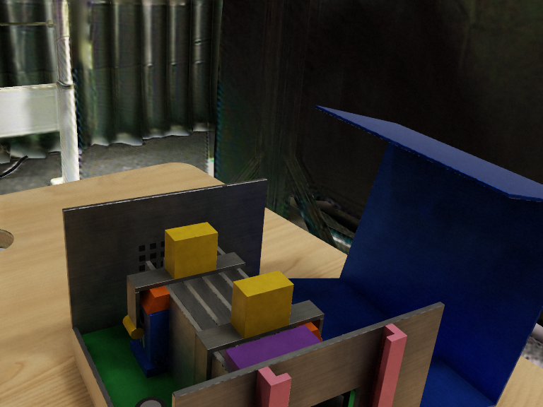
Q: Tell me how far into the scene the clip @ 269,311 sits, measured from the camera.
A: 275 mm
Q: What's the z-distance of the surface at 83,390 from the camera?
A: 331 mm
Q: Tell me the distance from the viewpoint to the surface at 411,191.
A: 399 mm
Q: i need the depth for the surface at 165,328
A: 315 mm
